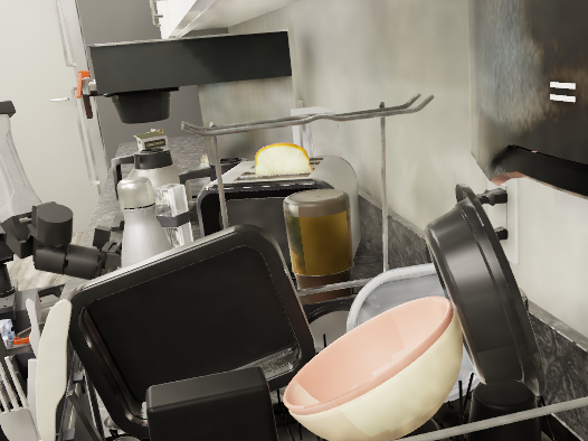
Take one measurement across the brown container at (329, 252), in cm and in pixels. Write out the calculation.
Actual span ≈ 8.8 cm
Edges: (289, 252), (353, 245)
Apparent span = √((353 - 289)² + (252 - 245)²) = 64 px
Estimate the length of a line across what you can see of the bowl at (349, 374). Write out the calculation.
Actual span ≈ 14.7 cm
Edges: (285, 406), (451, 306)
Apparent span = √((451 - 285)² + (406 - 306)²) = 194 px
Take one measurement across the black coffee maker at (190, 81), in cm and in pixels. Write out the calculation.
Actual span ≈ 53.7 cm
Edges: (76, 91), (291, 74)
Apparent span = √((291 - 76)² + (91 - 74)²) = 216 px
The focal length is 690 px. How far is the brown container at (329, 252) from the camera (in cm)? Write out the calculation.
Depth = focal length × actual span / apparent span = 690 × 8.8 / 64 = 94.9 cm
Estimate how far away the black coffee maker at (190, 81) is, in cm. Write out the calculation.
Depth = focal length × actual span / apparent span = 690 × 53.7 / 216 = 171.5 cm
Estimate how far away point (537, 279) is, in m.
0.775
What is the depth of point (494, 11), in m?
0.336
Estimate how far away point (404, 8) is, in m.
1.044
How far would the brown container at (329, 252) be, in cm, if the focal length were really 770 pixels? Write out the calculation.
Depth = focal length × actual span / apparent span = 770 × 8.8 / 64 = 105.9 cm
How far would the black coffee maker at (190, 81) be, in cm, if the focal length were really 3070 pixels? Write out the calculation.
Depth = focal length × actual span / apparent span = 3070 × 53.7 / 216 = 763.2 cm
